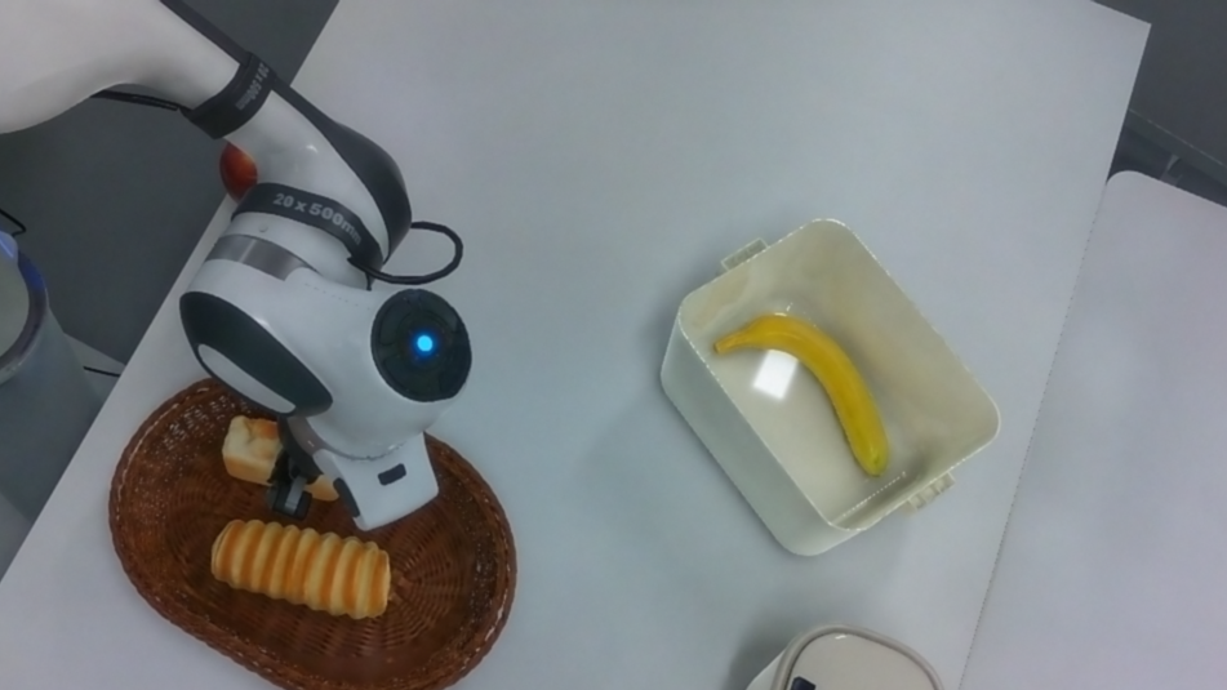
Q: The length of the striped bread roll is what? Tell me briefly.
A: Maybe 15.1 cm.
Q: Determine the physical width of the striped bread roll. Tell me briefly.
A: 6.5 cm
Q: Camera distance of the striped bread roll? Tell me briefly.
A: Somewhere near 102.3 cm.
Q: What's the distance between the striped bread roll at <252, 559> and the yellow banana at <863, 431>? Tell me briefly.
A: Roughly 55.8 cm in a straight line.
